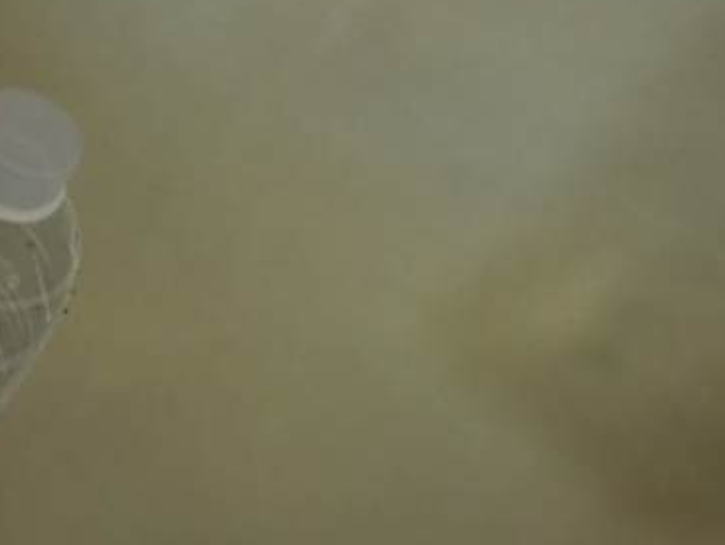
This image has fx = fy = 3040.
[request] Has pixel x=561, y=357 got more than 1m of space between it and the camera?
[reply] yes
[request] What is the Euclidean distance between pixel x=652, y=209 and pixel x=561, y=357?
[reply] about 0.10m
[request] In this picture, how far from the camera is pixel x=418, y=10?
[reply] about 1.18m
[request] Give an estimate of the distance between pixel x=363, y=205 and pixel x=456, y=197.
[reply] about 0.04m
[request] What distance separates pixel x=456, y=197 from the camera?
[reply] about 1.26m
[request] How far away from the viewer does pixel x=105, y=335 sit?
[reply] about 1.33m
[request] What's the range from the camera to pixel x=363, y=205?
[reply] about 1.26m
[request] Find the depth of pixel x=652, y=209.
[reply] about 1.27m
